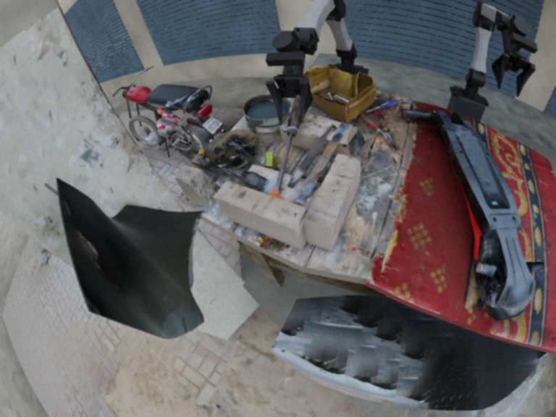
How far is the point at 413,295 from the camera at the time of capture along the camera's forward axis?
41.7cm

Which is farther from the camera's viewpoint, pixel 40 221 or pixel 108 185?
pixel 108 185

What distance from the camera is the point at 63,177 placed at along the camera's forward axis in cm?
34.8

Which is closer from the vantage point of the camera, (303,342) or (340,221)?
(340,221)

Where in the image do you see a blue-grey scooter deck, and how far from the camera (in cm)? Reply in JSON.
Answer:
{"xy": [491, 250], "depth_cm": 37.8}

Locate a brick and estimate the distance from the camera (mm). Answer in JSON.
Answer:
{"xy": [282, 213], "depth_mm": 462}

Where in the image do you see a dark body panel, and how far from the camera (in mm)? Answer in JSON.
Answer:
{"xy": [153, 284], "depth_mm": 320}

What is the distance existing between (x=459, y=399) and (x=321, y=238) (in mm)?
733

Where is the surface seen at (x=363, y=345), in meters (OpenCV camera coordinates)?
(0.264, 0.426, 0.635)

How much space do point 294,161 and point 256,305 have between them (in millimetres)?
1243

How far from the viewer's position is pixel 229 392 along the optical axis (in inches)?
51.82

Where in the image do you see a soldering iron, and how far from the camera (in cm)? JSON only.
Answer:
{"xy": [294, 119], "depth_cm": 62.8}

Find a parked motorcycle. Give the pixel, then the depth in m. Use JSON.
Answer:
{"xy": [182, 95], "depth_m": 1.850}

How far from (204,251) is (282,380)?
3.684 feet

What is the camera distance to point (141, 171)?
0.54 meters

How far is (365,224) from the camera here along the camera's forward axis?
533 millimetres

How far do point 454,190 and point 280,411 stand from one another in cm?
162.1

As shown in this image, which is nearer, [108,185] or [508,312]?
[508,312]

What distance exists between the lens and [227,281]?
113.1 cm

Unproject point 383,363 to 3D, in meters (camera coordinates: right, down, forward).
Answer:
(0.323, 0.476, 0.584)

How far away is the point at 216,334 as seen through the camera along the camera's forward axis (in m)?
1.31

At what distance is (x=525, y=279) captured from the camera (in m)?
0.29
